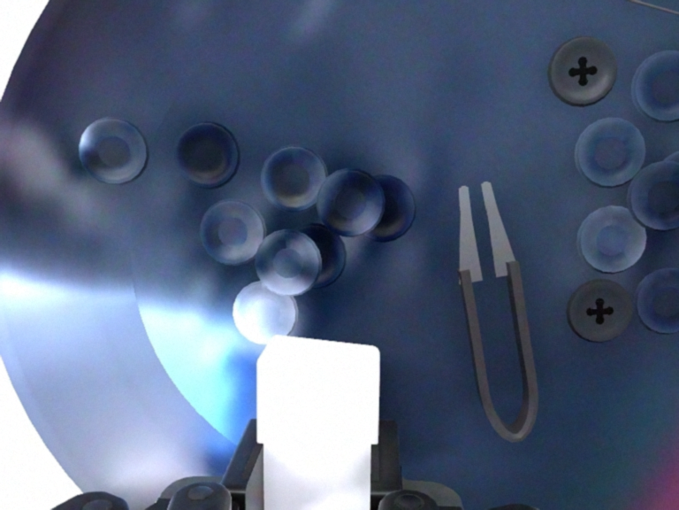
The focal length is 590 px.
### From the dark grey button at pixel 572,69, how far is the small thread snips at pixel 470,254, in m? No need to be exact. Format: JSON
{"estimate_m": 0.06}

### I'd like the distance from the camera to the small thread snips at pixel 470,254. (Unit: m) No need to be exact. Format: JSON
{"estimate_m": 0.17}

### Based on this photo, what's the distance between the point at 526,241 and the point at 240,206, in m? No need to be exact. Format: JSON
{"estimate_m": 0.09}

